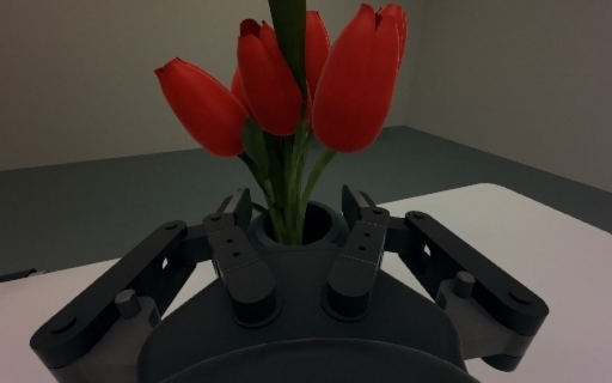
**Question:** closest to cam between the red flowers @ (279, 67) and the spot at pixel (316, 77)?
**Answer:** the red flowers @ (279, 67)

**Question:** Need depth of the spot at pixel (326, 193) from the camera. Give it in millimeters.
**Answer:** 2110 mm

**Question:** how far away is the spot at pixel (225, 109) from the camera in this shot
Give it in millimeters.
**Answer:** 112 mm

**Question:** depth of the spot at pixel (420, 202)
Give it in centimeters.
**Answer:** 54.6 cm

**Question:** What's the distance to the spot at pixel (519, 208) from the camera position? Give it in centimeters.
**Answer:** 50.9 cm

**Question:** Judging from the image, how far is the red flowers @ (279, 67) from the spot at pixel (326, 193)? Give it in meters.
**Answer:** 2.025 m

